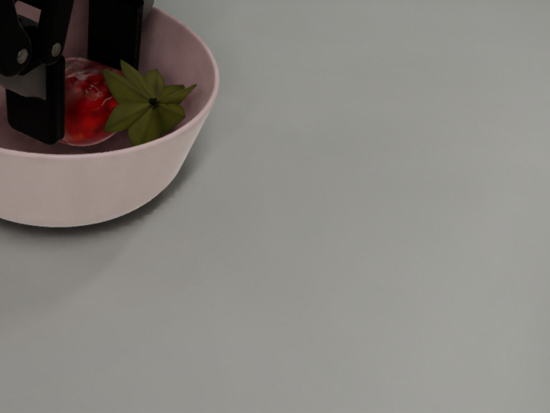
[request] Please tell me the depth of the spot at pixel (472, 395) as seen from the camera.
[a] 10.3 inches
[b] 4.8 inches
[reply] [a]
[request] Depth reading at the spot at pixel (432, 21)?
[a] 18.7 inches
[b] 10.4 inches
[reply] [a]
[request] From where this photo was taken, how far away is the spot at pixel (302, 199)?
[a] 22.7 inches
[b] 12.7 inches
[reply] [b]
